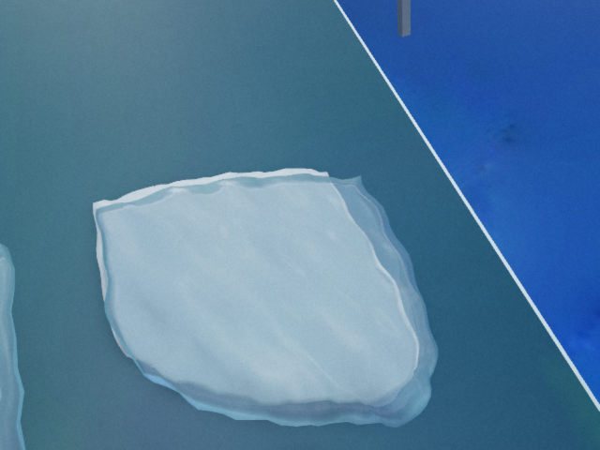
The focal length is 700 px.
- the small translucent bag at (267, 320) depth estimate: 33.5 cm
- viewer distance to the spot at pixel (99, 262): 39.7 cm
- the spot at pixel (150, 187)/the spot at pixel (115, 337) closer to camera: the spot at pixel (115, 337)
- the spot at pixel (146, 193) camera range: 43.6 cm
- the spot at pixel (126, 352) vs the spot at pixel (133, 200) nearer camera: the spot at pixel (126, 352)
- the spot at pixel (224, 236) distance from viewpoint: 39.3 cm
